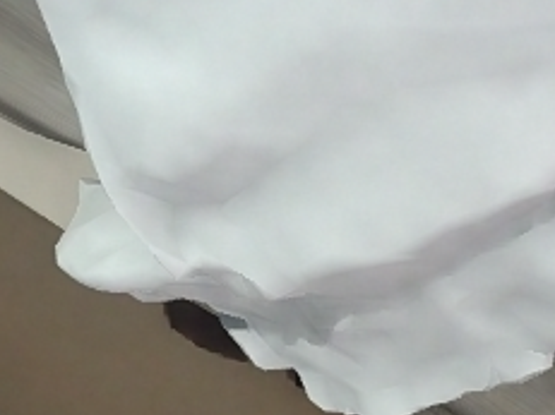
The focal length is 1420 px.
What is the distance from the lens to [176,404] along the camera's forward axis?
16.59 inches

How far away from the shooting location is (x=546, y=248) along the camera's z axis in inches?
10.43

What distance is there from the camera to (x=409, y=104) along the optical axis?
248 millimetres

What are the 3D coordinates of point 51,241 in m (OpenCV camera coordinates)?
(-0.067, 0.010, 0.420)

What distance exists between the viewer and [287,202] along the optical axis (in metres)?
0.282

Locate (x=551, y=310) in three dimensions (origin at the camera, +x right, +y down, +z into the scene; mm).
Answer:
(54, 20, 279)

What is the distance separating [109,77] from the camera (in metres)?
0.270

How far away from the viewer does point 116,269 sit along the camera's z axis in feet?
1.100

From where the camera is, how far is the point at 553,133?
0.238m

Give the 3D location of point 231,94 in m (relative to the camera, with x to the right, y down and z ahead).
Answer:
(-0.008, -0.021, 0.260)

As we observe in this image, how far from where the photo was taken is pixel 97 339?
0.421 metres

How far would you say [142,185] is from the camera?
0.943ft
